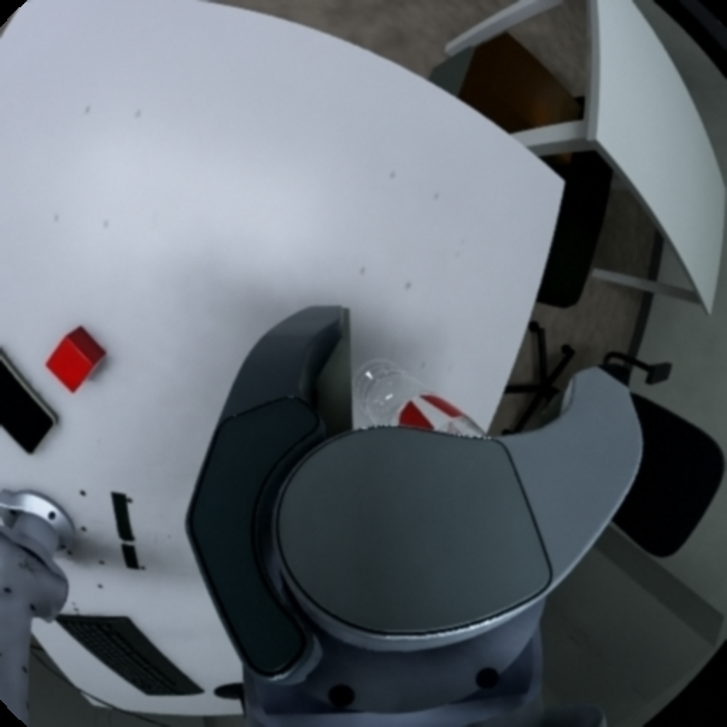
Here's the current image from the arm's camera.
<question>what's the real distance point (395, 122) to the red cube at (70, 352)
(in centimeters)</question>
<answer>Straight line: 39.3 cm.</answer>
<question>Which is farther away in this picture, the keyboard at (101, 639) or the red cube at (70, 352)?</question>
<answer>The keyboard, I'd say.</answer>
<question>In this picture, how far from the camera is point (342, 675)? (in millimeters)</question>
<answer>Approximately 39 mm.</answer>
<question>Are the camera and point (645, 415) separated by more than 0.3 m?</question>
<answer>Yep</answer>
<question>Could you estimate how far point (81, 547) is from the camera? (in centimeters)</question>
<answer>Around 31.1 cm.</answer>
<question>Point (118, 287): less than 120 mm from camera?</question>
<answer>Nope</answer>
